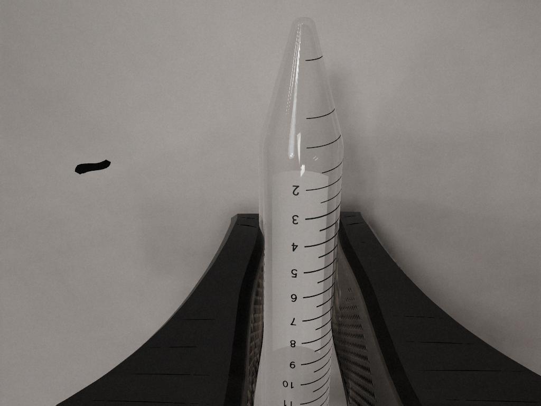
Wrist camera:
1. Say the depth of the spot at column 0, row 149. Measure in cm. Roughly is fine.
14 cm
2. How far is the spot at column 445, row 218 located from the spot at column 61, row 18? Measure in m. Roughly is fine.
0.10 m
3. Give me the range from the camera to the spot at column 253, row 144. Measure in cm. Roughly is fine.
14 cm
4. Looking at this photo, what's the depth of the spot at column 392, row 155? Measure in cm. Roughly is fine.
14 cm
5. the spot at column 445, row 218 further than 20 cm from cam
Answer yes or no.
no
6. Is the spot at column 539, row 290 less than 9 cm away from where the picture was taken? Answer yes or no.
no
